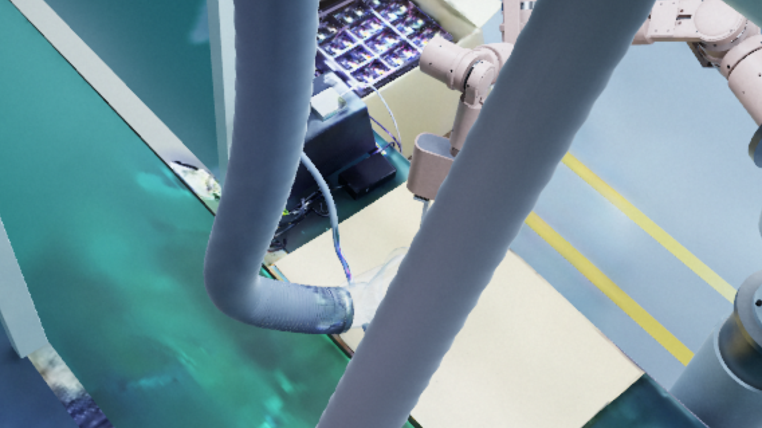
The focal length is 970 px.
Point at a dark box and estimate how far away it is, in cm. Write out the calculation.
Location: (328, 125)
Edges: (328, 71), (356, 159)
Apparent size = sqrt((356 - 328)**2 + (159 - 71)**2) = 92 px
True size ~ 18.5 cm
Distance from the camera = focal length * true size / apparent size = 970 * 18.5 / 92 = 195.1 cm
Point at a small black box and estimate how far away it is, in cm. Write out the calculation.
Location: (368, 173)
Edges: (344, 189), (390, 162)
Apparent size = sqrt((390 - 344)**2 + (189 - 162)**2) = 53 px
True size ~ 10.8 cm
Distance from the camera = focal length * true size / apparent size = 970 * 10.8 / 53 = 197.7 cm
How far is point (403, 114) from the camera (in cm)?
237.6
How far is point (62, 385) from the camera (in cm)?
159.7
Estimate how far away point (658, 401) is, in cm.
171.1
